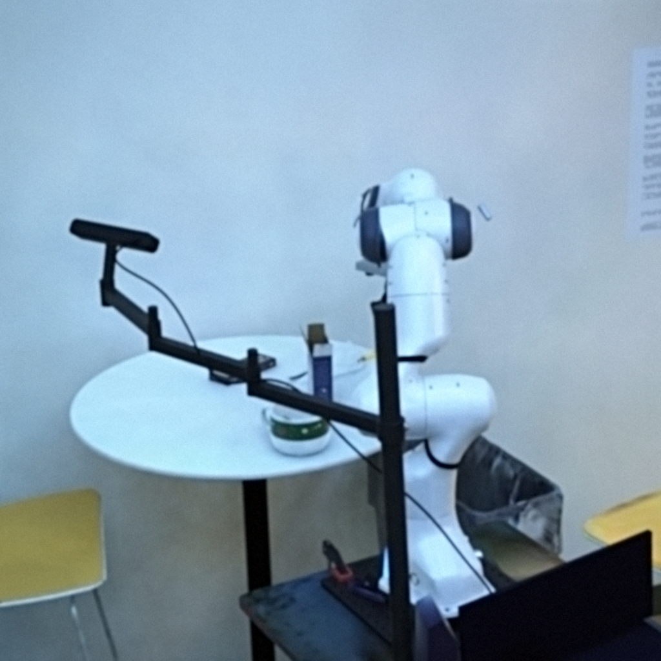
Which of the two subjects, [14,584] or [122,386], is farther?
[122,386]

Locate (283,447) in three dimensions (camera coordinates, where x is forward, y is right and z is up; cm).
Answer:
(298.8, -9.3, -23.0)

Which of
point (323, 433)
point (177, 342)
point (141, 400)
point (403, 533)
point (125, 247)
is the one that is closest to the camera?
point (403, 533)

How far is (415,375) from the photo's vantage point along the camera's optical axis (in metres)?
2.634

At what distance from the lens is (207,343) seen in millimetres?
3607

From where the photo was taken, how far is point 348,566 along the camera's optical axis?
292.8 cm

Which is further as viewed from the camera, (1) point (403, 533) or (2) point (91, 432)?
(2) point (91, 432)

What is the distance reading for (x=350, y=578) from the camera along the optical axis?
9.356 feet

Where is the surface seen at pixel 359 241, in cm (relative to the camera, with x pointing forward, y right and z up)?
(274.5, 5.2, 16.1)

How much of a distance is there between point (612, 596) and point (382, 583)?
504 millimetres

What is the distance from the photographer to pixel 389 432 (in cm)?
219.8

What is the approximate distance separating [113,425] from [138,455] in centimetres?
16.9

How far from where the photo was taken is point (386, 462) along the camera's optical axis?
2.221 metres

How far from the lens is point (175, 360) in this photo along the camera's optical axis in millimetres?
3509

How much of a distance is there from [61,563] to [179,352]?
919mm

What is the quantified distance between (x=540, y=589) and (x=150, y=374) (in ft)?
4.529

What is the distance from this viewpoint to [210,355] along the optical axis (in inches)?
95.52

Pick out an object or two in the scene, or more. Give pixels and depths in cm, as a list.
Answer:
- yellow seat (64, 554): 323.6 cm
- dark blue box (319, 387): 317.6 cm
